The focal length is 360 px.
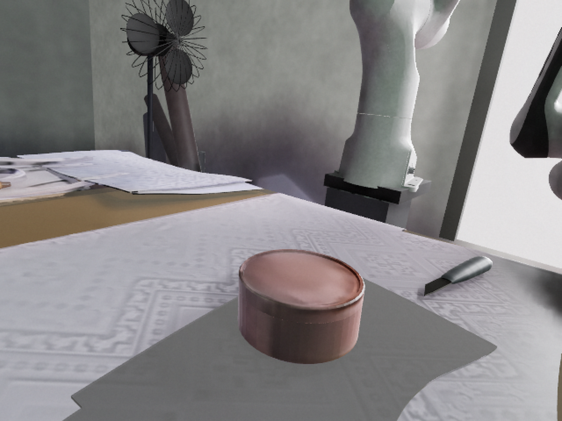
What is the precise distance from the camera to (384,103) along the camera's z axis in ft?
2.248

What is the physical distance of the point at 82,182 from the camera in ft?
1.953

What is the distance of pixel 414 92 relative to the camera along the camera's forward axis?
0.692 metres

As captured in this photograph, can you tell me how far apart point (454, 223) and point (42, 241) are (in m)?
1.433

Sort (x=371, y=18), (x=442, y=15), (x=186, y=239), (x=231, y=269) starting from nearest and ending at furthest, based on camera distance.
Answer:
(x=231, y=269), (x=186, y=239), (x=371, y=18), (x=442, y=15)

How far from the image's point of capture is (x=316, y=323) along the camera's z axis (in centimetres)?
21.4

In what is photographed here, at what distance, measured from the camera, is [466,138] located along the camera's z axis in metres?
1.368

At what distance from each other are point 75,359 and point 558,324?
376 millimetres

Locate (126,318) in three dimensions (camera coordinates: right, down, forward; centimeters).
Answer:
(-11.1, 7.7, 25.6)

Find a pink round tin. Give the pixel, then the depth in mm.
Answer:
(316,342), 218 mm

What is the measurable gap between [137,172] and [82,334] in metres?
0.484

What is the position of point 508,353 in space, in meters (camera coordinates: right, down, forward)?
(0.168, 0.106, 0.264)

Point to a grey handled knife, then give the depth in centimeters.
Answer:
(471, 267), 37.4 centimeters

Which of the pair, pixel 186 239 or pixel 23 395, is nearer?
pixel 23 395

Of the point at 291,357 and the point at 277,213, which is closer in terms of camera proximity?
the point at 291,357

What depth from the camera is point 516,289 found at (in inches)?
14.62

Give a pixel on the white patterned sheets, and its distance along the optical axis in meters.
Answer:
(155, 182), 0.607 meters

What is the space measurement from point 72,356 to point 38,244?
190mm

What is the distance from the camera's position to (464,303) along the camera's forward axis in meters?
0.332

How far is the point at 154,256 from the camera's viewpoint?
0.357 meters
